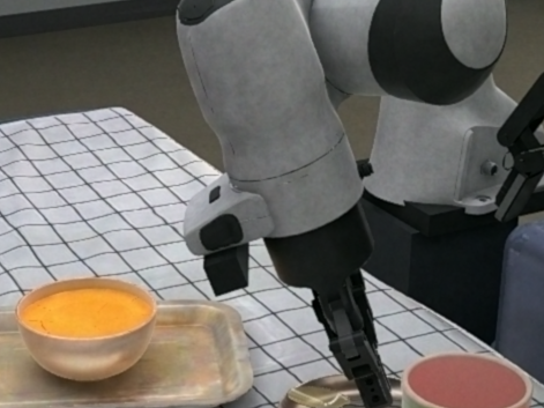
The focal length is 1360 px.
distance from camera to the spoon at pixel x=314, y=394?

approx. 106.1 cm

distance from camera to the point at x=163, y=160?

approx. 160.0 cm

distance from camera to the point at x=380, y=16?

approx. 89.3 cm

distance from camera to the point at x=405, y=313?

approx. 124.1 cm

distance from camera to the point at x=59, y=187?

approx. 152.2 cm

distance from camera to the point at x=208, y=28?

approx. 89.3 cm

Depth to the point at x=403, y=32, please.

approx. 88.0 cm

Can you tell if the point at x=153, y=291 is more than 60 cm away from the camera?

yes

